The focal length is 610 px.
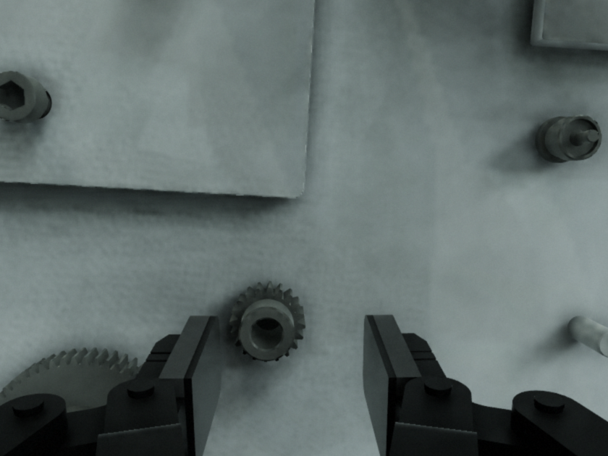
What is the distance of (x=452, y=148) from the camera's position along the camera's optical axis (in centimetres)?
18.4

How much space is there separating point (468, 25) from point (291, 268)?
0.293 feet

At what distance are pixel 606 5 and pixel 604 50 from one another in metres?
0.014

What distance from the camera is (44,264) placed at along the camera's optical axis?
7.20 inches

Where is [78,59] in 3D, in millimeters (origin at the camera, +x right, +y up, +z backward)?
(-61, 45, -165)

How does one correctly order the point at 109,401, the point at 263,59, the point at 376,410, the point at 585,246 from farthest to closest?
the point at 585,246 → the point at 263,59 → the point at 376,410 → the point at 109,401

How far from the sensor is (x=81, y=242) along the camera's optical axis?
0.183 meters

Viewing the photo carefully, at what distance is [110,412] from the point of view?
0.104 meters

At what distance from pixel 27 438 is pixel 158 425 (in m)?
0.020

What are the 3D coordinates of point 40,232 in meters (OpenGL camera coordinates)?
(-0.079, -0.001, -0.182)

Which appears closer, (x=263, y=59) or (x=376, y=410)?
(x=376, y=410)

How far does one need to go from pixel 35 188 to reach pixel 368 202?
0.099 meters

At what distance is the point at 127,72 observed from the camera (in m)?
0.165

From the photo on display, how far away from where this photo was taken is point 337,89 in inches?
7.13

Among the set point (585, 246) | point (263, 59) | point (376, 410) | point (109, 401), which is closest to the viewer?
point (109, 401)

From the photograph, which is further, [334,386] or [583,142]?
[334,386]

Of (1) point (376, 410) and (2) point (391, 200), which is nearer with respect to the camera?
(1) point (376, 410)

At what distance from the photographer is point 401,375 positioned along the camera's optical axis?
4.73 inches

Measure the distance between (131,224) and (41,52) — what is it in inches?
2.09

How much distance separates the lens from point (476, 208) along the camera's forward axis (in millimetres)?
186

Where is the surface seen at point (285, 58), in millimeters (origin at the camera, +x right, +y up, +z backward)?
(-5, 46, -166)

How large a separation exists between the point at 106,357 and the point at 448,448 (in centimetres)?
12.7

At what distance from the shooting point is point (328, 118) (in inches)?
7.15
